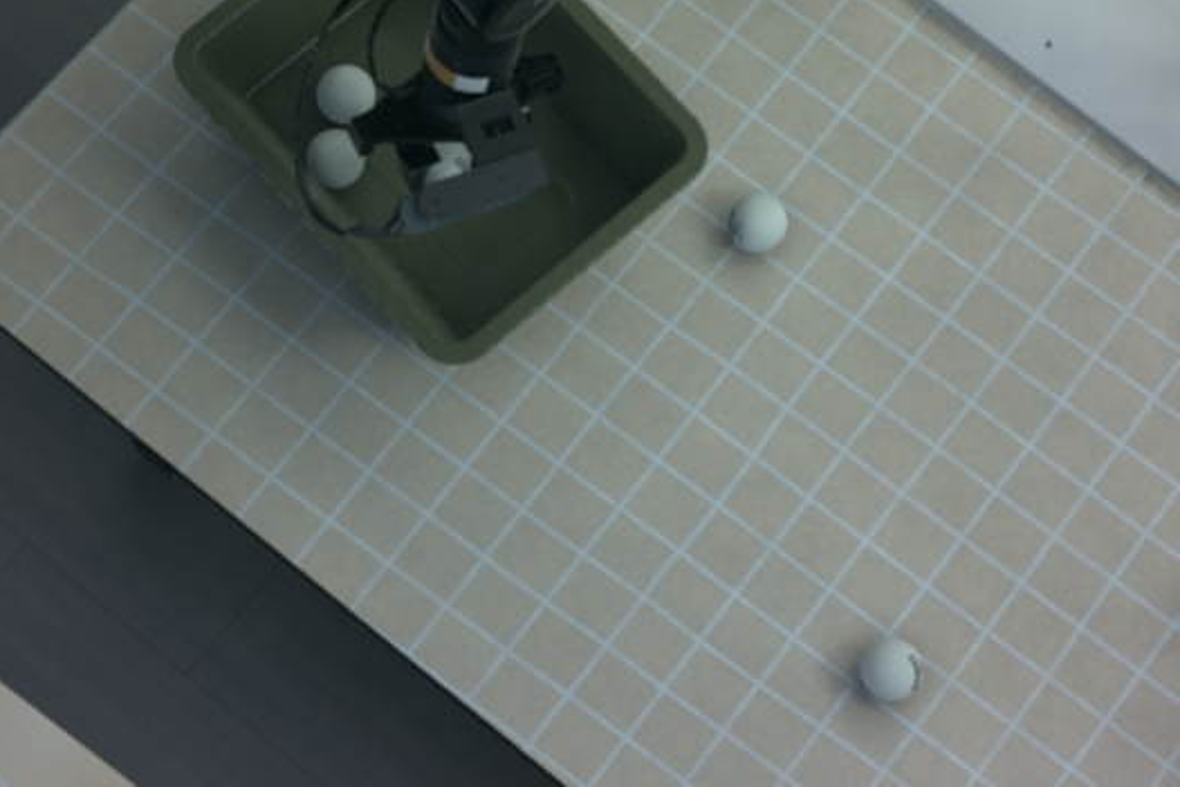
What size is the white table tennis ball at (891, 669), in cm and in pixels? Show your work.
Real span ≈ 3.9 cm
Opposite edges: (861, 669), (922, 669)
Apparent span = 922 - 861 = 61 px
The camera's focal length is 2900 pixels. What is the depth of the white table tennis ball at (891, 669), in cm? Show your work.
Distance = focal length × real span / apparent span = 2900 × 3.9 / 61 = 185.4 cm
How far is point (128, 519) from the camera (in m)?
2.693
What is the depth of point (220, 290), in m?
1.983
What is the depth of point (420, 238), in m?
1.991
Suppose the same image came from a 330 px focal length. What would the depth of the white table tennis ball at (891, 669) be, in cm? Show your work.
Distance = focal length × real span / apparent span = 330 × 3.9 / 61 = 21.1 cm
